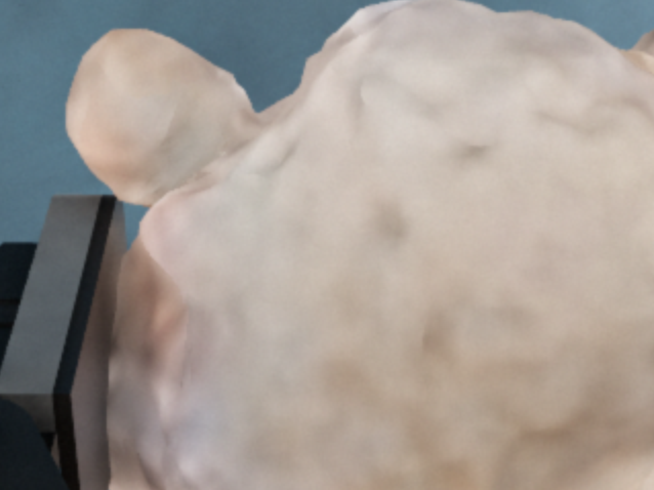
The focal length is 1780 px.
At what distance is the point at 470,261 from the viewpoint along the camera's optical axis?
0.16 meters

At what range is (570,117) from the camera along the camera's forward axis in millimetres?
165

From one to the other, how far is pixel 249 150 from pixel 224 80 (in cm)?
1.0

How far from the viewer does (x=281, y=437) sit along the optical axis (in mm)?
163

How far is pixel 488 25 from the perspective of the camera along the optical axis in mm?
171

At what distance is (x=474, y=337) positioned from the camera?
15.8cm

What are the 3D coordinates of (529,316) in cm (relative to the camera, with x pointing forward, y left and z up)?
(15.9, -1.8, -0.6)

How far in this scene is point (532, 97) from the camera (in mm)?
163

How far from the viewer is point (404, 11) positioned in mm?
169

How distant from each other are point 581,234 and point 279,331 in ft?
0.09

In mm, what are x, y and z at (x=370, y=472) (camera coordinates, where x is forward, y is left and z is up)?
(162, -4, -21)

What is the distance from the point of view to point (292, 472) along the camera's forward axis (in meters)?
0.16

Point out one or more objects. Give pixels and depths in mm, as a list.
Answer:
- plush keychain [441,310]: 160 mm

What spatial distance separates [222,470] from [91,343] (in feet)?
0.06
